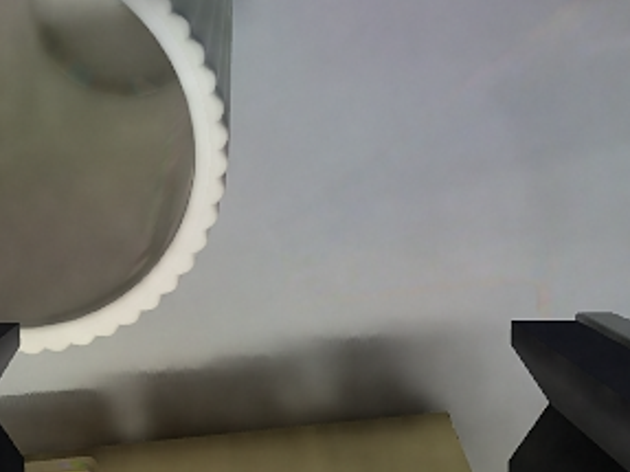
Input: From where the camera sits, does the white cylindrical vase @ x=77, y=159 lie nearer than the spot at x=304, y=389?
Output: yes
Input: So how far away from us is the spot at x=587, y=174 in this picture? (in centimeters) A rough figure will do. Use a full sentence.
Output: The camera is separated from the spot at x=587, y=174 by 38 centimeters.
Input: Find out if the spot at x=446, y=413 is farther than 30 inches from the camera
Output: no
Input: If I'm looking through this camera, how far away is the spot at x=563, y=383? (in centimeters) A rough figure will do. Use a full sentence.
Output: The spot at x=563, y=383 lies at roughly 10 centimeters from the camera.
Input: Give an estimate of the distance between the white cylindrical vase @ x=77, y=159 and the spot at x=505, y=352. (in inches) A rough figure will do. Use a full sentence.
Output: Between the white cylindrical vase @ x=77, y=159 and the spot at x=505, y=352, the distance is 8 inches.
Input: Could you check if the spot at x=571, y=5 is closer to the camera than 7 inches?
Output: no
